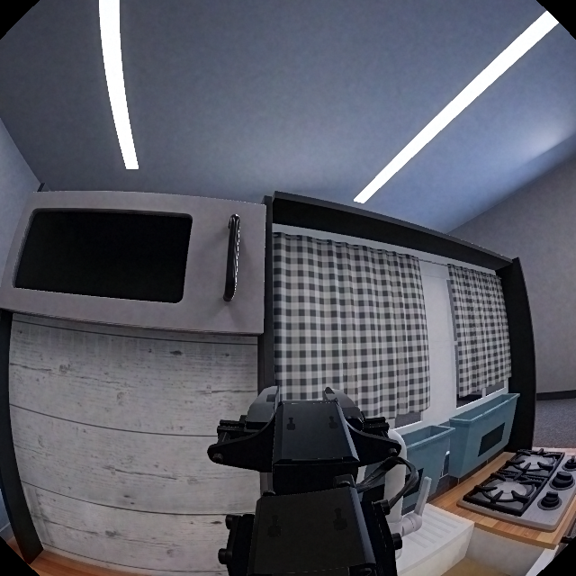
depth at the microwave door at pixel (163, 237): 0.252 meters
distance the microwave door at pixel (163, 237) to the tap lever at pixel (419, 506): 0.493 meters
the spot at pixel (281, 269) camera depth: 0.343 meters
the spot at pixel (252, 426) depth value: 0.123 meters
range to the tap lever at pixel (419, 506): 0.253 meters
